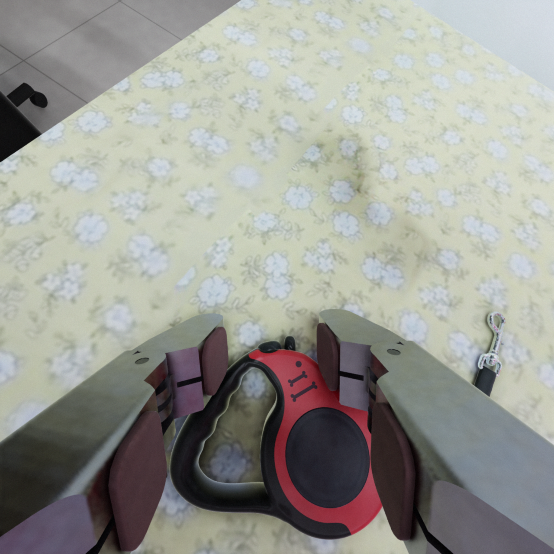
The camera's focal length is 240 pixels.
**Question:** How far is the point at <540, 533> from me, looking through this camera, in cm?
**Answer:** about 3.8 centimetres

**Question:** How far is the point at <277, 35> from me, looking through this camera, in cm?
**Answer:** about 27.0 centimetres

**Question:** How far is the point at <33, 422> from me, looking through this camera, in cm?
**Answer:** about 6.6 centimetres

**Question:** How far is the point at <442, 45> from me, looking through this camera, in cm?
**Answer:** about 30.0 centimetres

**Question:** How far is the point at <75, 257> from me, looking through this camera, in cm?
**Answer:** about 18.1 centimetres

